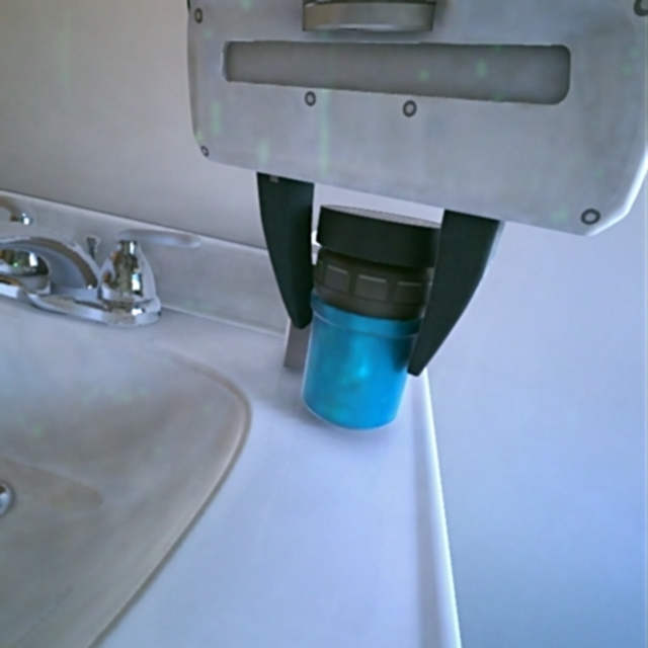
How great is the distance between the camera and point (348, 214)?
192 mm

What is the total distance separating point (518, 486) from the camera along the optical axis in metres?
0.40

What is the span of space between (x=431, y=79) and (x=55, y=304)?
318mm

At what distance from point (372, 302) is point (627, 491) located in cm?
36.2

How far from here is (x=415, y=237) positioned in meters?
0.19

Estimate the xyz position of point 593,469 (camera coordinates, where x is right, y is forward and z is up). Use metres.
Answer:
(0.258, 0.377, -0.139)

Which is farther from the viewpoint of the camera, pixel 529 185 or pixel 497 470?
pixel 497 470

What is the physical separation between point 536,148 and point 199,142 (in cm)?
16.2

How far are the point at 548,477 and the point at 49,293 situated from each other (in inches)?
18.91

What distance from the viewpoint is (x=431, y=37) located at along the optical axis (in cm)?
13.2

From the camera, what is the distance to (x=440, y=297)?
183 mm

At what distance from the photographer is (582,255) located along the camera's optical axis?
32.5 cm

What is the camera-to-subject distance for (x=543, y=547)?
412mm

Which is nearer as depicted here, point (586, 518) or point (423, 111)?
point (423, 111)

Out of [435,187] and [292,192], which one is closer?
[435,187]

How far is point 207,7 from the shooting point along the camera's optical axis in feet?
0.56

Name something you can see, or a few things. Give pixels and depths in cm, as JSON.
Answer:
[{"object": "faucet", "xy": [57, 250], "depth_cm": 30.5}]

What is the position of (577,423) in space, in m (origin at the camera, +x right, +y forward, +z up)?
(0.236, 0.367, -0.093)
